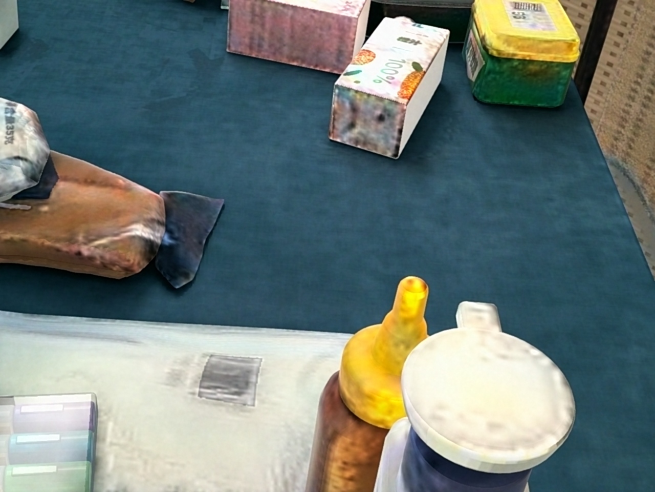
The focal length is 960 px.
- At what distance from the camera does pixel (522, 476) appear?
- roughly 246 mm
- From the camera's point of view, is pixel (2, 17) more than 2000 mm away? Return a boolean.
- false
- what is distance of pixel (433, 307) to the camera
- roughly 562 mm
